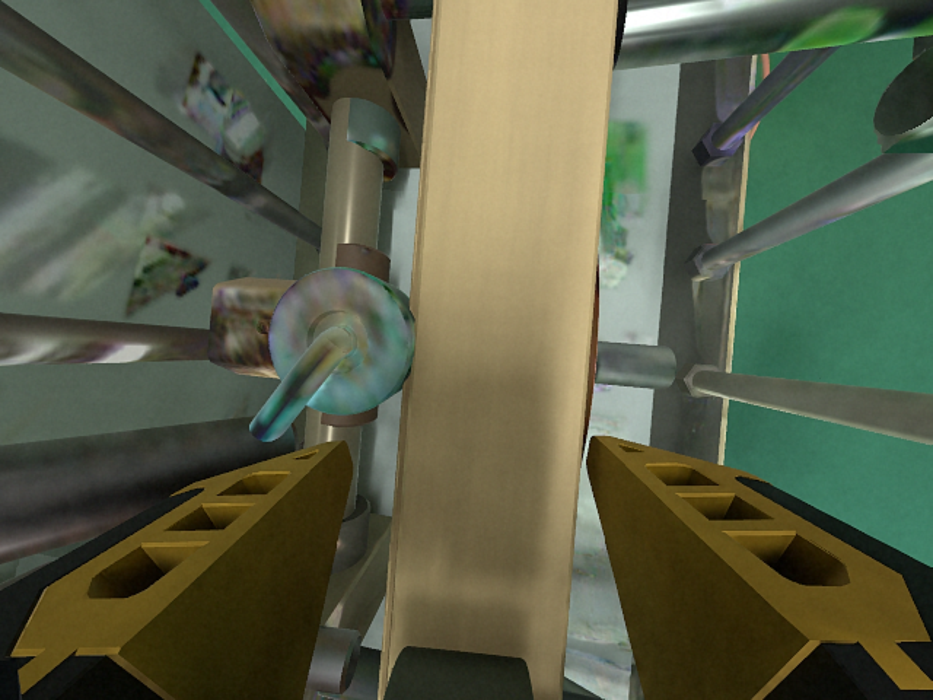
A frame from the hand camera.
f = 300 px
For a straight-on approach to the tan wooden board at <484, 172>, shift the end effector five millimetres right and seventy-eight millimetres up.
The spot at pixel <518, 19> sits ninety-two millimetres from the camera.
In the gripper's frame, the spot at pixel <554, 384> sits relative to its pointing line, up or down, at twenty-one millimetres up.
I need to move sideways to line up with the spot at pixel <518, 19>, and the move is fifteen millimetres right.
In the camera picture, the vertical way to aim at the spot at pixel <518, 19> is up.
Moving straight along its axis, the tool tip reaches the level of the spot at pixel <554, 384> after six millimetres.
